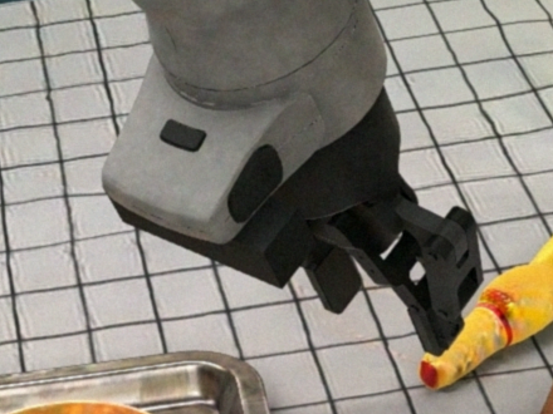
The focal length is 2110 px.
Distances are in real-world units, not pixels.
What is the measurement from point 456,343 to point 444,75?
0.323m

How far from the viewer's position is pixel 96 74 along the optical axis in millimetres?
1394

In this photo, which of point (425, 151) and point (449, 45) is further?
point (449, 45)

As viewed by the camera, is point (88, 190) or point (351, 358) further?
point (88, 190)

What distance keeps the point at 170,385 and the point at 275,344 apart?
7.2cm

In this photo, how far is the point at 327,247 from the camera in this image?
100.7 cm

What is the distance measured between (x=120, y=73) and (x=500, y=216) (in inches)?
12.10

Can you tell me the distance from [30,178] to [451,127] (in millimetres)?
261

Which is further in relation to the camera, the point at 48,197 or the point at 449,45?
the point at 449,45

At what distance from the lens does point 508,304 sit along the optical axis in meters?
1.093

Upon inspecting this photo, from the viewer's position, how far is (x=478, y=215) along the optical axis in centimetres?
121.9

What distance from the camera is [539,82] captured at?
1348 millimetres

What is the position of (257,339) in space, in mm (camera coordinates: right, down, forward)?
(-10, 71, 1126)

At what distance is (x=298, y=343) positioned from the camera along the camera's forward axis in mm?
1120

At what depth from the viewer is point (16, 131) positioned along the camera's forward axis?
4.378 ft

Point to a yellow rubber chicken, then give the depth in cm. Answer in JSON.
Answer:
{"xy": [502, 305], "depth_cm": 109.2}

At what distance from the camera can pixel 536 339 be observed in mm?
1111

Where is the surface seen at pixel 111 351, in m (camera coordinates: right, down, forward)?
(-0.088, 0.077, 1.122)
